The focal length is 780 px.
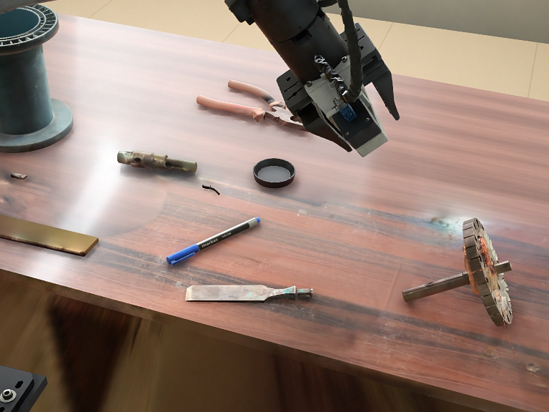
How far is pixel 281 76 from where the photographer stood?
78.8cm

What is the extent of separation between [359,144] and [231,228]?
0.376 meters

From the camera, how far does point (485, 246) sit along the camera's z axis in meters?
0.865

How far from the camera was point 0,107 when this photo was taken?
45.91 inches

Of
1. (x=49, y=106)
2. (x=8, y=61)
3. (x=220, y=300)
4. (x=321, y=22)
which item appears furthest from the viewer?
(x=49, y=106)

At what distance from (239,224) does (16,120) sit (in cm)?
39.6

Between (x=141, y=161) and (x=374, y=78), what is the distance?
49.5cm

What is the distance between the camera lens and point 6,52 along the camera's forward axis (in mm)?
1081

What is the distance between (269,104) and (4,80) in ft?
1.339

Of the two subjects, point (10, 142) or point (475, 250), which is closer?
point (475, 250)

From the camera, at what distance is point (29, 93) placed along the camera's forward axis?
3.814ft

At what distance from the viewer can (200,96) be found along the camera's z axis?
1.294 metres

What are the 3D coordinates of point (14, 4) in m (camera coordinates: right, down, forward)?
(-0.197, -0.153, 0.601)

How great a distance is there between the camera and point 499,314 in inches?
33.51

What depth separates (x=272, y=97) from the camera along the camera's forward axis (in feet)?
4.259

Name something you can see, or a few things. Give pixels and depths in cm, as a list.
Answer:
- pliers (279, 112): 126.1 cm
- grey metal chisel (214, 292): 94.6 cm
- flat metal strip (21, 229): 103.1 cm
- blue marker pen (254, 220): 104.6 cm
- slotted disc (480, 252): 85.9 cm
- shallow black round container (282, 177): 113.5 cm

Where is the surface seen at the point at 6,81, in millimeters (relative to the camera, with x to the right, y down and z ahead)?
(-384, -178, 1137)

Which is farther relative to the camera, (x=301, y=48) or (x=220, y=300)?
(x=220, y=300)
